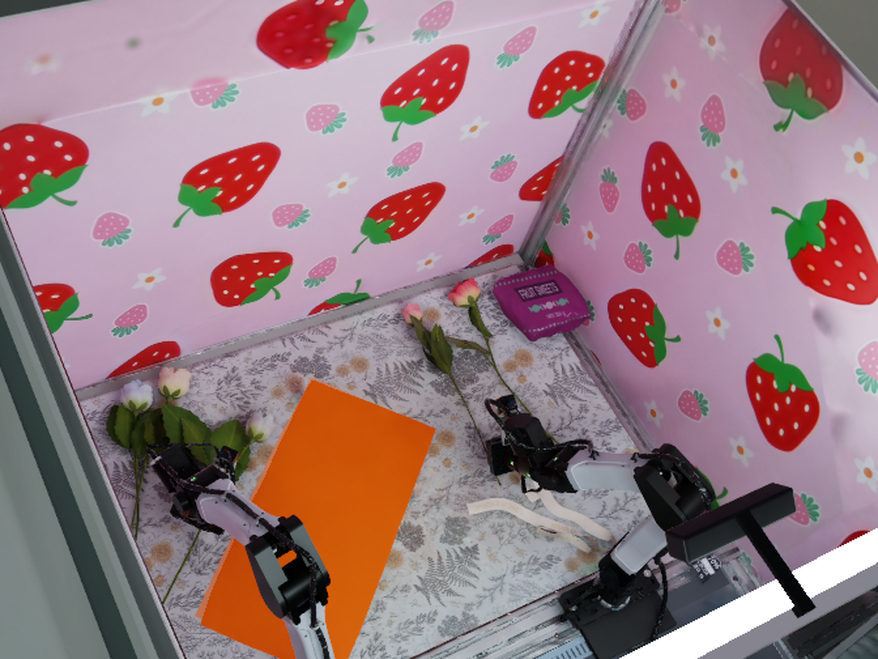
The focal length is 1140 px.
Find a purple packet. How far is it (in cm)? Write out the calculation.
Position in the image: (549, 301)
Edge pixels: (503, 313), (579, 292)
Apparent size = √((579 - 503)² + (313 - 292)²) = 79 px
Real size ≈ 17.5 cm
Distance = focal length · real size / apparent size = 1140 · 17.5 / 79 = 252.5 cm
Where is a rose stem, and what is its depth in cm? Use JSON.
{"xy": [427, 339], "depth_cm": 237.6}
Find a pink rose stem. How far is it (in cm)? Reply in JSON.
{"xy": [467, 290], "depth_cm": 246.5}
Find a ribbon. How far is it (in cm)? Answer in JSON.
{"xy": [481, 507], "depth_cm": 223.6}
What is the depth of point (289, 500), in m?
2.171
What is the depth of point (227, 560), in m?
2.081
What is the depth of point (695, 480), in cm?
178.9
